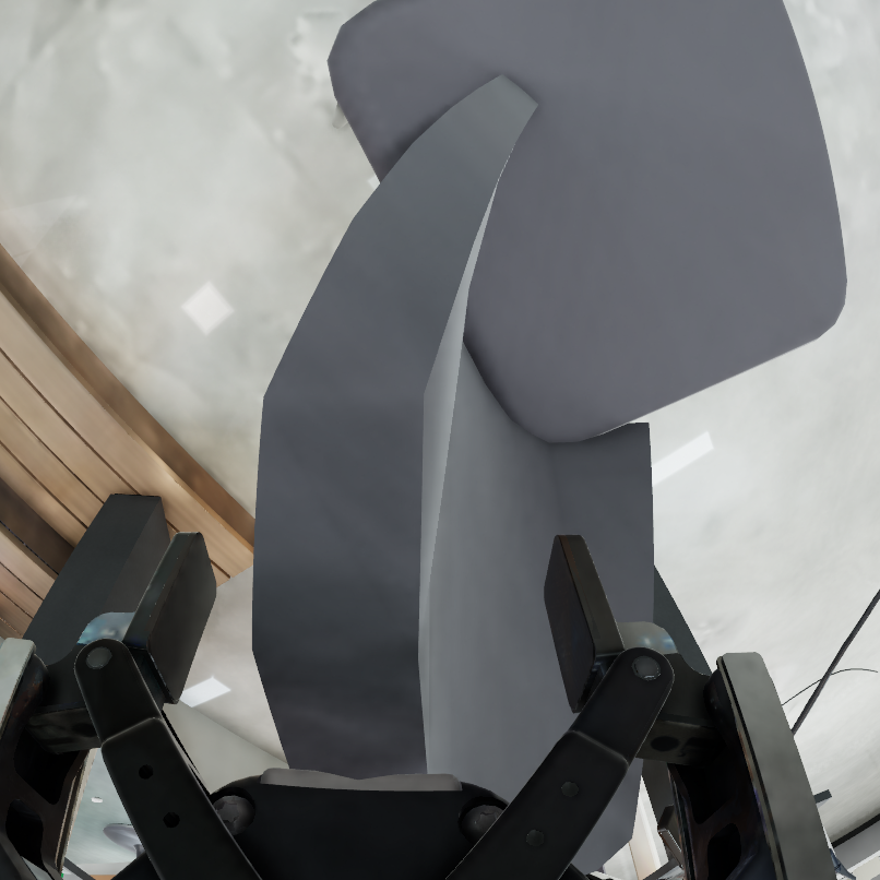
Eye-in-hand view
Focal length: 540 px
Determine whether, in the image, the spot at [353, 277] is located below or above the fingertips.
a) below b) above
b)
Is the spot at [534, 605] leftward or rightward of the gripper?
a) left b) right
b)
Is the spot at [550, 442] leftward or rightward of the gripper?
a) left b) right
b)
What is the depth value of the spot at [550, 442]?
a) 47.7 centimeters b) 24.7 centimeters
a)
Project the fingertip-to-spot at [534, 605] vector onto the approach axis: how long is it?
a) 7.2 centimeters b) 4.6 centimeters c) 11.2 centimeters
c)
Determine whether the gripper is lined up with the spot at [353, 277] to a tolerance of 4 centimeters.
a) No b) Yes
a)
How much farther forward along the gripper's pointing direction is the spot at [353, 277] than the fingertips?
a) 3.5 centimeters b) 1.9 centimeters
b)
